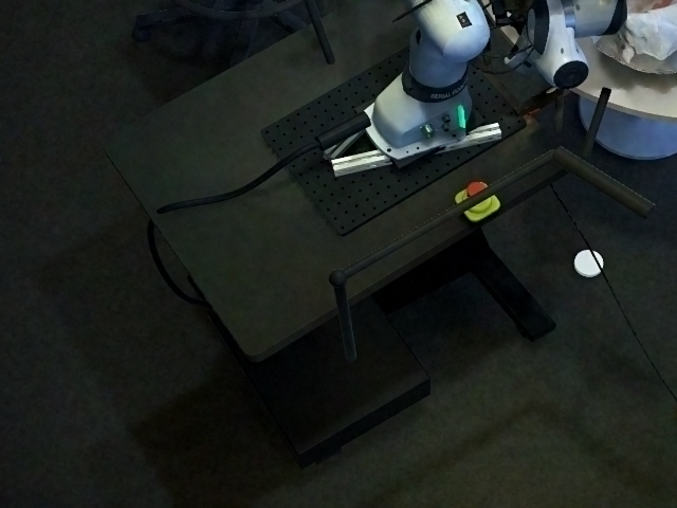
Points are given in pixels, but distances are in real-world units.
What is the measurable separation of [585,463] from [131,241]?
50.60 inches

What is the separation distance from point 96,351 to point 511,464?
106.0 cm

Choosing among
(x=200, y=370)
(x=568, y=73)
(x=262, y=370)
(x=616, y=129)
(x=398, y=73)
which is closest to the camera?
(x=568, y=73)

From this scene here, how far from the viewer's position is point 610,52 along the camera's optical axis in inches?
107.50

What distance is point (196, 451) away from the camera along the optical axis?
321.8 centimetres

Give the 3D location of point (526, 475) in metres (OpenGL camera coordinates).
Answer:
(0.440, -0.519, -3.146)

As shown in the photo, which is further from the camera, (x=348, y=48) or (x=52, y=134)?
(x=52, y=134)

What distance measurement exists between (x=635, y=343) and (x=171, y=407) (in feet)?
3.76

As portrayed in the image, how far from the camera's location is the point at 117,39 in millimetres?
3828

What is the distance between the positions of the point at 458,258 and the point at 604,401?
49.0 cm

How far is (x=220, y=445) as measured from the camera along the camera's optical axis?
3.22 metres

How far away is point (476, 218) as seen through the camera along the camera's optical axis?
2.58 m

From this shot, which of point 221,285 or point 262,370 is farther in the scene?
point 262,370

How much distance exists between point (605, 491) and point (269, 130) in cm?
116.9

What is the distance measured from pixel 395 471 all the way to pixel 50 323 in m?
0.96

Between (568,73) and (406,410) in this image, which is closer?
(568,73)

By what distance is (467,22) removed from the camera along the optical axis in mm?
2328

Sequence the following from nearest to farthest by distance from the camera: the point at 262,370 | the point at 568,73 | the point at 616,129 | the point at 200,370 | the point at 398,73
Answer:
the point at 568,73 < the point at 398,73 < the point at 262,370 < the point at 200,370 < the point at 616,129

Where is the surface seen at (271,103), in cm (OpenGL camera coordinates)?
(-13.9, 31.3, -278.9)

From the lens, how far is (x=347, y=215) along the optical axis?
263.0 centimetres

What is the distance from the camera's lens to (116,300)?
3.43 meters

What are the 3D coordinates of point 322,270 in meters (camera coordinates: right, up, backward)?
(-0.032, -0.032, -2.591)

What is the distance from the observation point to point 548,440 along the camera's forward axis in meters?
3.18
